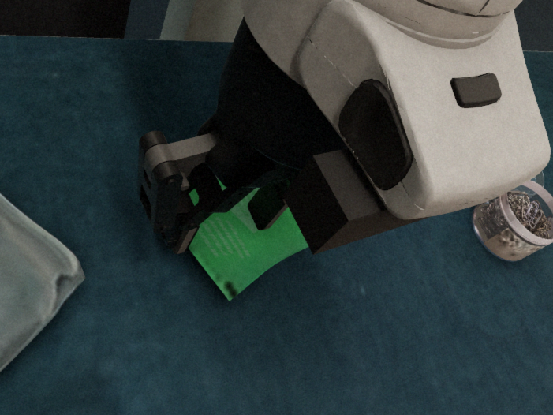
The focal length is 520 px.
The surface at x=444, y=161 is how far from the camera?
156 millimetres

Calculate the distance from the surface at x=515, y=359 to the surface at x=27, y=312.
343 millimetres

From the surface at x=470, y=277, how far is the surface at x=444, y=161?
292 millimetres

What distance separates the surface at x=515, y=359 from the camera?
395 millimetres

